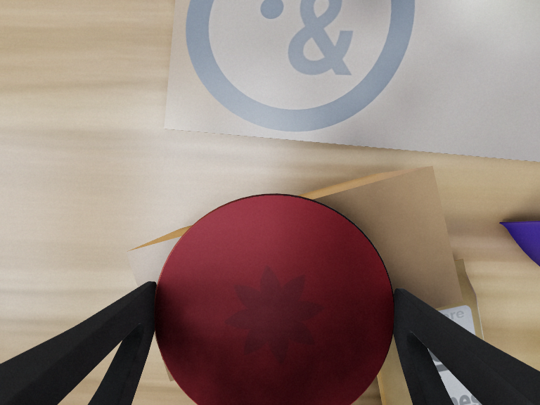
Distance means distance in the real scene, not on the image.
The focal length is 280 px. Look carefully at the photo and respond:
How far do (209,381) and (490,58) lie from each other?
0.875ft

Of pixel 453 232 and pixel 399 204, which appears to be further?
pixel 453 232

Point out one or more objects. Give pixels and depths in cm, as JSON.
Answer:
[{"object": "red round coaster", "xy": [289, 264], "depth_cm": 10.5}]

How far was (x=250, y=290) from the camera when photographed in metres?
0.106

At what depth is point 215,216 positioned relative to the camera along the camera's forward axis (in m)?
0.105

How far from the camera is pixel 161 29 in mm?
208

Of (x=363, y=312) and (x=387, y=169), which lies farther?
(x=387, y=169)

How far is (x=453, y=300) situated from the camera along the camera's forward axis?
137 millimetres

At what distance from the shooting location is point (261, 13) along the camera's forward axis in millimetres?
205

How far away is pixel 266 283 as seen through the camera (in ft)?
0.346

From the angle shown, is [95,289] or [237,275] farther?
[95,289]

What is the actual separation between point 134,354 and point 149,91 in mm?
182

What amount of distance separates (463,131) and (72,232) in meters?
0.302

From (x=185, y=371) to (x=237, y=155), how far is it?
5.71 inches

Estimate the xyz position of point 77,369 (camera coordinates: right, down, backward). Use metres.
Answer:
(-0.045, 0.039, -0.066)

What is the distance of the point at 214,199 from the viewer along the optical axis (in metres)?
0.214

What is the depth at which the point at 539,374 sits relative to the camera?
6.0 cm

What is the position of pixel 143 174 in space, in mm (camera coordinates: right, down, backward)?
(-96, -21, -214)
